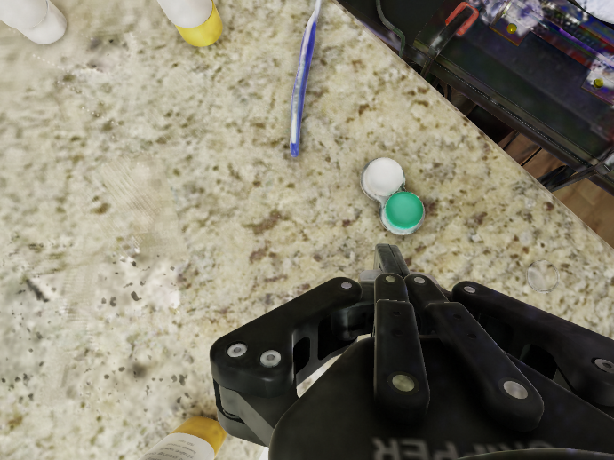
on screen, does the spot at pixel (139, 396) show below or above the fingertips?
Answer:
Below.
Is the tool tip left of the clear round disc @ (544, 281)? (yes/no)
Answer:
Yes.
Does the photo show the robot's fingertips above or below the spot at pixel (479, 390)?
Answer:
Above.
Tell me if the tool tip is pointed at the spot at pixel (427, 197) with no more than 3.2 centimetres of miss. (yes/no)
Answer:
No.
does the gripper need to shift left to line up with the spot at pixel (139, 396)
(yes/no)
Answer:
Yes.
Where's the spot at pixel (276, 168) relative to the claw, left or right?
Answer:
Left.
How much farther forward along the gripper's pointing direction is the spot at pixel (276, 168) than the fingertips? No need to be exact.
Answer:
Roughly 11 centimetres.
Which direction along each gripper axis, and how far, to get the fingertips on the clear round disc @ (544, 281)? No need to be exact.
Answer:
Right by 14 centimetres, then down by 5 centimetres, then forward by 6 centimetres.
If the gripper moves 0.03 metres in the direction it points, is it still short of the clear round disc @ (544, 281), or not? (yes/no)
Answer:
Yes.
